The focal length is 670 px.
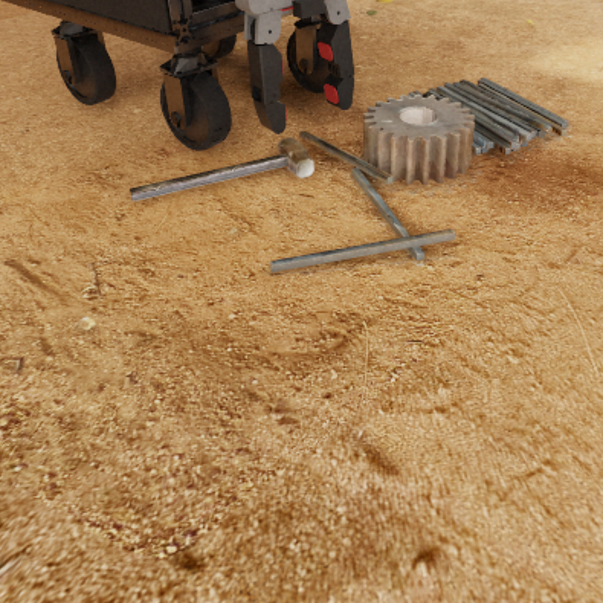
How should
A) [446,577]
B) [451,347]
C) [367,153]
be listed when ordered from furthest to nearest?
[367,153]
[451,347]
[446,577]

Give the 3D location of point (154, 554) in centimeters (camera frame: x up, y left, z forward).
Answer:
(-19.9, 11.6, 57.0)

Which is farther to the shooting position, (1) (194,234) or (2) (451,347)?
(1) (194,234)

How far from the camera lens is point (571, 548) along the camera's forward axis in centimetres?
55.7

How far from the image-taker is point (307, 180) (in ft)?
3.471

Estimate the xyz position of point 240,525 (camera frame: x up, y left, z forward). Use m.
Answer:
(-0.183, 0.050, 0.587)

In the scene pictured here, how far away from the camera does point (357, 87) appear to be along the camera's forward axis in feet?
4.439

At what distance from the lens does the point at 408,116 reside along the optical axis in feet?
3.544

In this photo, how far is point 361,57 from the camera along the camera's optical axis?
4.899 feet

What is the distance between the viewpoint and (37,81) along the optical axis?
1.443m

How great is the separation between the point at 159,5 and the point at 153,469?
24.40 inches

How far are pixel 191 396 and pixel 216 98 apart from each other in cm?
55.7

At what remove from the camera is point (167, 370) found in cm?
74.3

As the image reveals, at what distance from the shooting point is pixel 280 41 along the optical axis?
5.151ft

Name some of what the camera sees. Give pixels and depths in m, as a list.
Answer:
- hammer (290, 148): 1.065 m
- grey steel gear (434, 145): 1.006 m
- grey metal rod (417, 241): 0.881 m

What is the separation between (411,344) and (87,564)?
1.272ft

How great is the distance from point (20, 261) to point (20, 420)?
0.293 m
